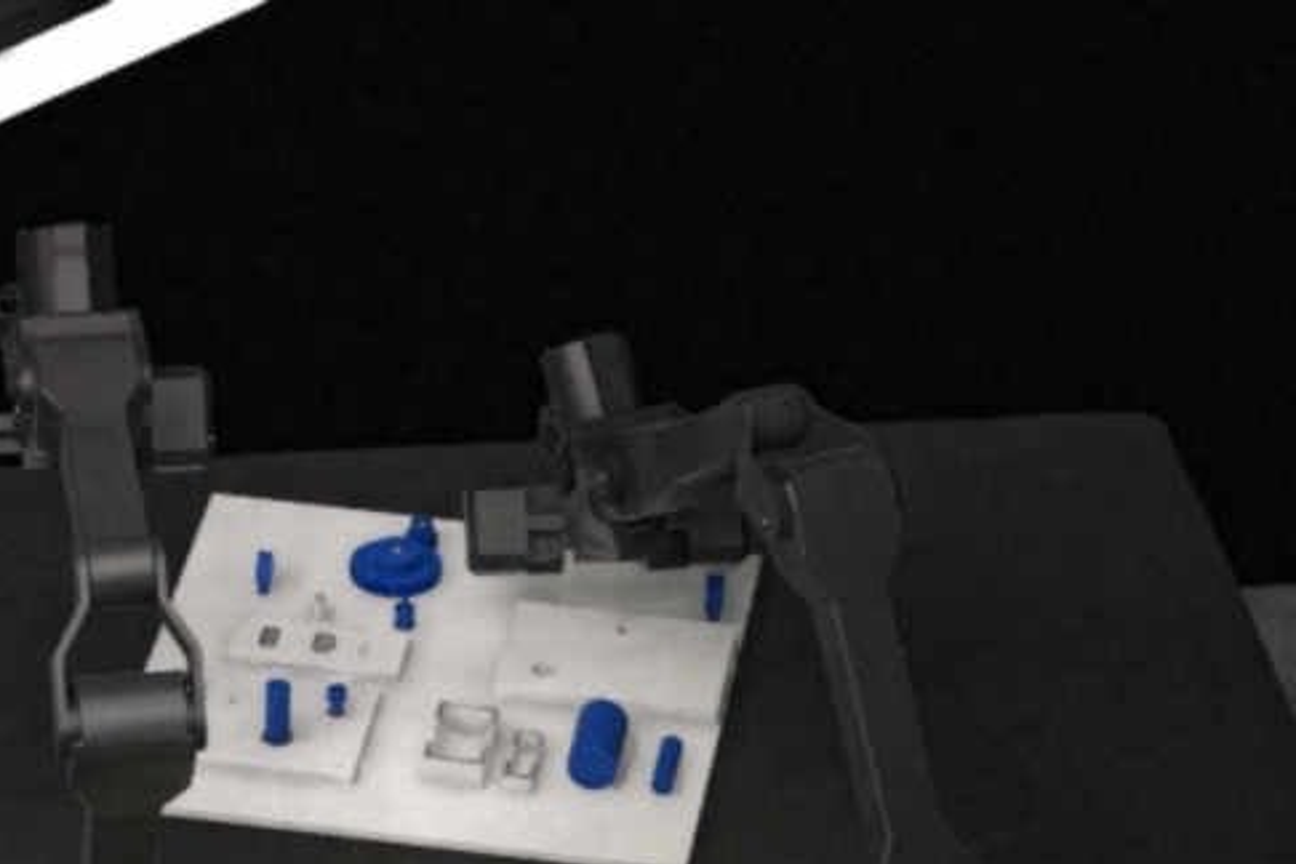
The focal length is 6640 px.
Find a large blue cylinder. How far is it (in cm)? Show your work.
Position in the image: (598, 764)
Opposite edges: (586, 789), (608, 701)
Span in the image = √((608 - 586)² + (789 - 701)²) = 91 px
Actual span ≈ 6.2 cm
Depth = focal length · actual span / span in the image = 6640 · 6.2 / 91 = 452.4 cm
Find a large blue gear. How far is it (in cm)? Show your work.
Position in the image: (385, 569)
Opposite edges: (350, 568), (442, 568)
Span in the image = 442 - 350 = 92 px
Actual span ≈ 6.2 cm
Depth = focal length · actual span / span in the image = 6640 · 6.2 / 92 = 447.5 cm
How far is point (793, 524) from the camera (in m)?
3.96
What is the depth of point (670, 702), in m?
4.36
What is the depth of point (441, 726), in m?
4.33
